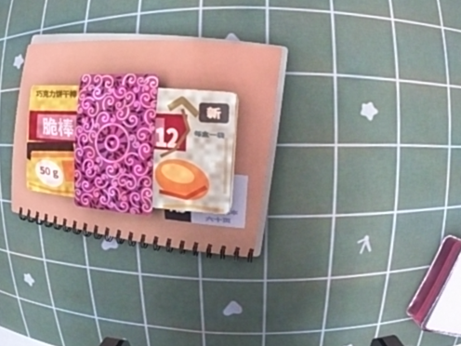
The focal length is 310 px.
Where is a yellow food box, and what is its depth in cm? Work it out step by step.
Pixel: (191, 156)
Opposite edges: (190, 210), (198, 90)
Span in pixels = √((198 − 190)² + (210 − 90)²) = 120 px
Physical span ≈ 7.4 cm
Depth = focal length × physical span / span in pixels = 310 × 7.4 / 120 = 19.1 cm
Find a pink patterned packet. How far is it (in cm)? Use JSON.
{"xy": [110, 153], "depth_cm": 18.3}
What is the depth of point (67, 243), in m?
0.218
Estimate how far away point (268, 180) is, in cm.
20.4
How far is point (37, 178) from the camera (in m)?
0.186
